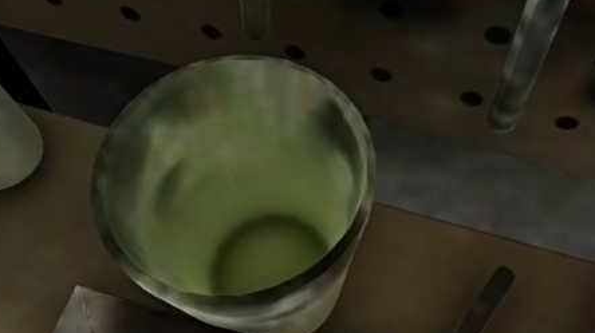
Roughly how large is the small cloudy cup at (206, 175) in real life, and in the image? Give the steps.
True size ≈ 3.9 cm
Opposite edges: (104, 136), (361, 235)
Size in the image = √((361 − 104)² + (235 − 136)²) = 275 px
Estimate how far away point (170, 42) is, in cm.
16.8
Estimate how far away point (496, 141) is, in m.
0.160
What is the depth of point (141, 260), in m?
0.077
